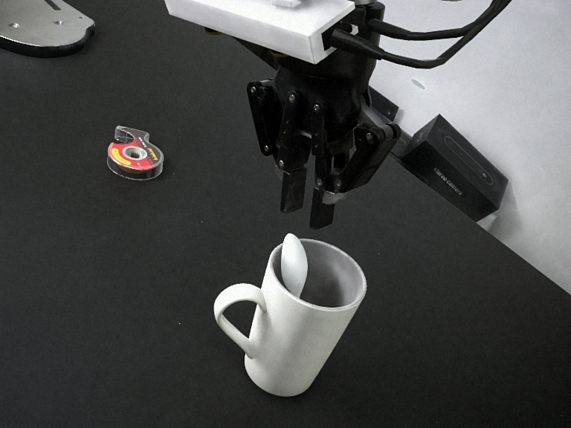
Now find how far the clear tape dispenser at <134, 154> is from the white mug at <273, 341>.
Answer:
14.4 in
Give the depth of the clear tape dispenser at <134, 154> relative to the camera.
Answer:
31.2 in
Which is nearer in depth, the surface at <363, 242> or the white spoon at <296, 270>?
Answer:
The white spoon at <296, 270>
